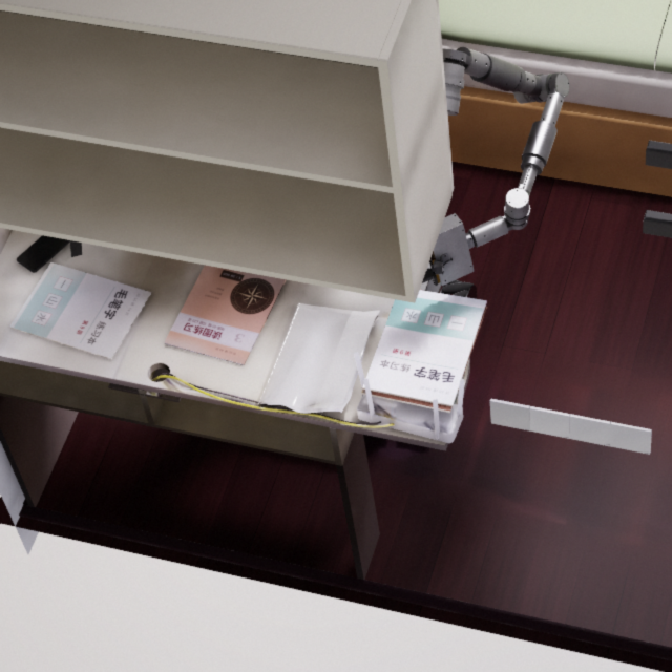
The estimated depth of the surface at (17, 253) from the camera is 4.9 meters.
In this image, the depth of the black phone seen at (40, 247) is roughly 4.9 meters.
In this photo, of the surface at (431, 484) and the white wall socket panel seen at (568, 431), the more distant one is the surface at (431, 484).
